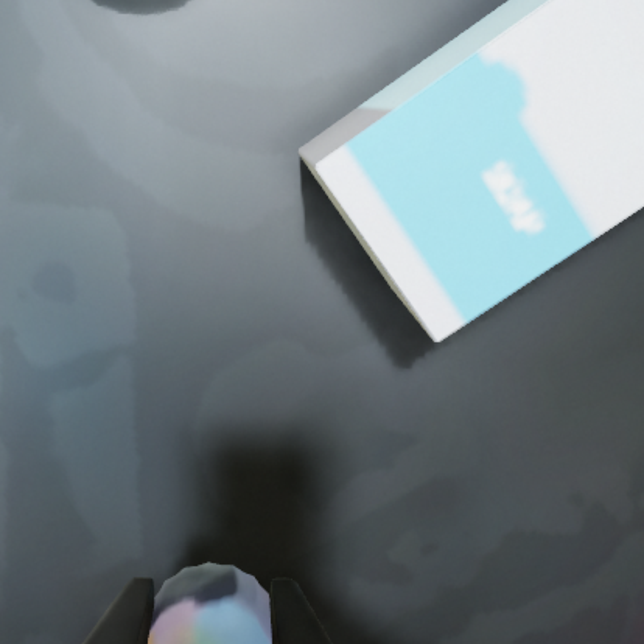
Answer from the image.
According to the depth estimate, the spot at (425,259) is 132 mm from the camera.
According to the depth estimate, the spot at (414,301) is 134 mm from the camera.
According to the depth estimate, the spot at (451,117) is 126 mm from the camera.
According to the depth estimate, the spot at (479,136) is 127 mm from the camera.
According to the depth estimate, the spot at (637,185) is 132 mm from the camera.
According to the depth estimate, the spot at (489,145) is 128 mm from the camera.
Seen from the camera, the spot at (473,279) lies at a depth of 134 mm.
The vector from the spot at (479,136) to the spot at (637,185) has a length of 27 mm.
